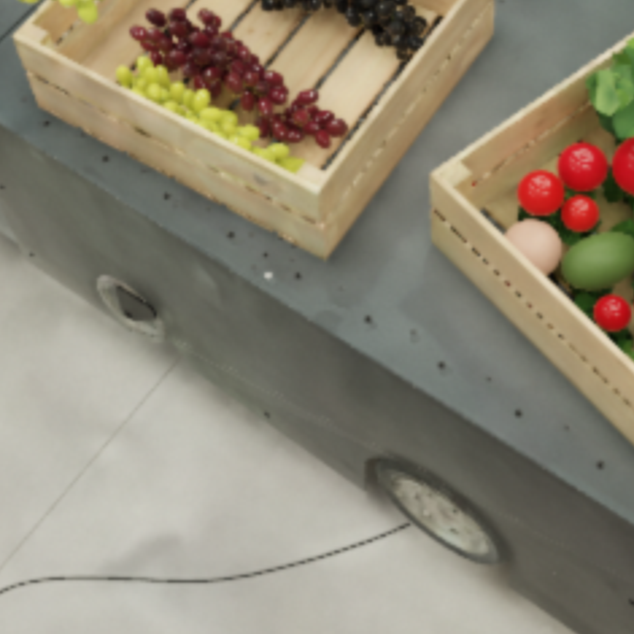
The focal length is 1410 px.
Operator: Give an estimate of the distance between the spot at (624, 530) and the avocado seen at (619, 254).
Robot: Roughly 0.28 m.
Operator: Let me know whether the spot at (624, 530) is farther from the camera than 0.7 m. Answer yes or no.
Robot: yes
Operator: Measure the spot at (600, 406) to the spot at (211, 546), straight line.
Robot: Around 0.68 m.
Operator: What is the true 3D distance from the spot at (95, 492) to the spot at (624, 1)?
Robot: Looks like 0.98 m.
